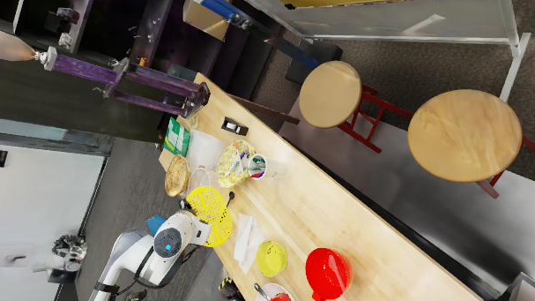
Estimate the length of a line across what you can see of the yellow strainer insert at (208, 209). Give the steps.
True size ≈ 22.8 cm
Endpoints: (200, 187), (222, 243)
Apparent size = sqrt((222 - 200)^2 + (243 - 187)^2) = 60 px
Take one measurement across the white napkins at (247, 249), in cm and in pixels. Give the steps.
True size ≈ 22.2 cm
Endpoints: (245, 274), (252, 217)
Apparent size = sqrt((252 - 245)^2 + (274 - 217)^2) = 57 px
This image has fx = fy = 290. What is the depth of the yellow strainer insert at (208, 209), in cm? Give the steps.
Depth = focal length * true size / apparent size = 290 * 22.8 / 60 = 110.2 cm
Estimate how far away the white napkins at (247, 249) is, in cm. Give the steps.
Depth = focal length * true size / apparent size = 290 * 22.2 / 57 = 112.9 cm
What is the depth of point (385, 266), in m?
0.802
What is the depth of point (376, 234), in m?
0.834
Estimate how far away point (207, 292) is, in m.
2.645
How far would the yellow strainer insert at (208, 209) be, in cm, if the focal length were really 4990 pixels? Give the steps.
Depth = focal length * true size / apparent size = 4990 * 22.8 / 60 = 1896.2 cm
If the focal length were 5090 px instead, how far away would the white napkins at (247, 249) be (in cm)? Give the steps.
Depth = focal length * true size / apparent size = 5090 * 22.2 / 57 = 1982.4 cm
